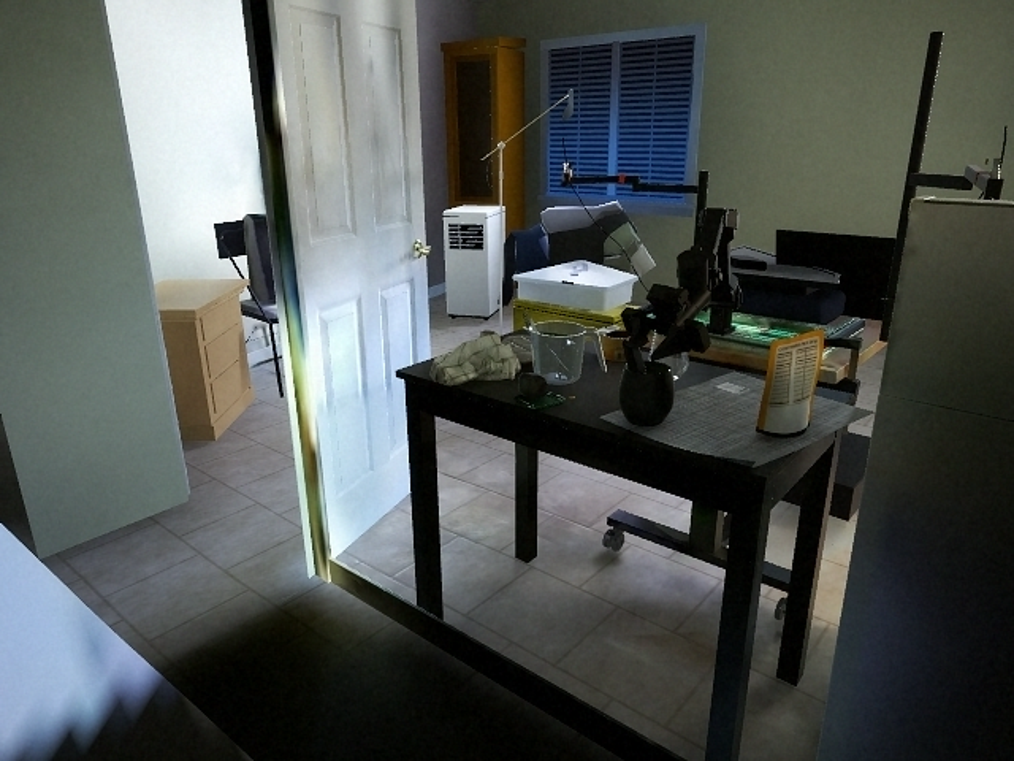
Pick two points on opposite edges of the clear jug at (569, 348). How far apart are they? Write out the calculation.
Actual span ≈ 15.5 cm
Opposite edges: (532, 358), (600, 341)
Span in pixels = √((600 − 532)² + (358 − 341)²) = 70 px
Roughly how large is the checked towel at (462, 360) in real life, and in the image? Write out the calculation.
Actual span ≈ 19.5 cm
Opposite edges: (432, 364), (516, 355)
Span in pixels = √((516 − 432)² + (364 − 355)²) = 84 px
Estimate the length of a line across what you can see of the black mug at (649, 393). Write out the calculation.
Actual span ≈ 10.5 cm
Opposite edges: (617, 393), (674, 393)
Span in pixels = 674 − 617 = 57 px
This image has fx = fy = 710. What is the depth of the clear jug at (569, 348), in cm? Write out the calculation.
Depth = focal length × actual span ÷ span in pixels = 710 × 15.5 ÷ 70 = 157.2 cm
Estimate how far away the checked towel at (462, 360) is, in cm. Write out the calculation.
Depth = focal length × actual span ÷ span in pixels = 710 × 19.5 ÷ 84 = 164.8 cm
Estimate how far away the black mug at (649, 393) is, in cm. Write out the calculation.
Depth = focal length × actual span ÷ span in pixels = 710 × 10.5 ÷ 57 = 130.8 cm
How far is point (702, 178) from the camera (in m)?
2.118
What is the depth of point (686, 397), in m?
1.515
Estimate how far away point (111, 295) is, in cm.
233.2
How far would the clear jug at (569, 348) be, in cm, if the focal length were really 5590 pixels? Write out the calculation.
Depth = focal length × actual span ÷ span in pixels = 5590 × 15.5 ÷ 70 = 1237.8 cm
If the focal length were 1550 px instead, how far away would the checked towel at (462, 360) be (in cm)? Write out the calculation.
Depth = focal length × actual span ÷ span in pixels = 1550 × 19.5 ÷ 84 = 359.8 cm
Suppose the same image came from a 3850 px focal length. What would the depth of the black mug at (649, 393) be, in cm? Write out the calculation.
Depth = focal length × actual span ÷ span in pixels = 3850 × 10.5 ÷ 57 = 709.2 cm
